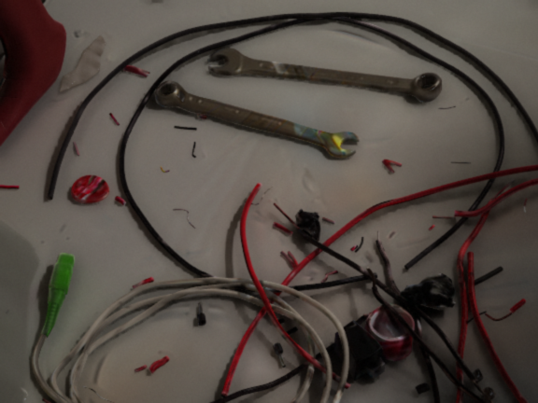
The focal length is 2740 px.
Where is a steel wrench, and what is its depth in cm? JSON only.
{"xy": [317, 138], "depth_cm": 158.3}
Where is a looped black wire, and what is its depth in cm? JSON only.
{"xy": [498, 118], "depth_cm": 159.6}
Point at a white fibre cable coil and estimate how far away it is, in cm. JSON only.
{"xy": [60, 293], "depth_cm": 149.0}
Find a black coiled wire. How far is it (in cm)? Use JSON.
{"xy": [500, 81], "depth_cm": 161.8}
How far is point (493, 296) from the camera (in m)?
1.50
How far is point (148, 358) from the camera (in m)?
1.47
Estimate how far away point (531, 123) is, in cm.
159.2
